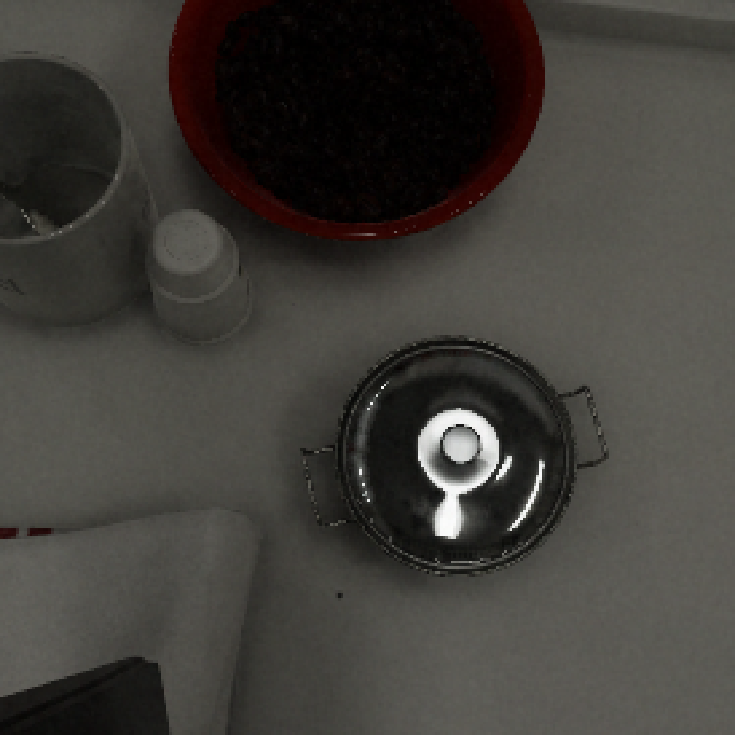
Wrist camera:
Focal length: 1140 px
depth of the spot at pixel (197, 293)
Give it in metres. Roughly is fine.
0.46 m
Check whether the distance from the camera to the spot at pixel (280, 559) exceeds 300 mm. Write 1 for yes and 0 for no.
1
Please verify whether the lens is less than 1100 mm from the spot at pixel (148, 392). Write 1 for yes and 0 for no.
1
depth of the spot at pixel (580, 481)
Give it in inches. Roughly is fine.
20 in
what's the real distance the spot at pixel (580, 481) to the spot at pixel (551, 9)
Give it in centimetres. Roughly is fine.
23 cm
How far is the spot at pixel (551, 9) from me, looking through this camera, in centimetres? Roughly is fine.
55 cm
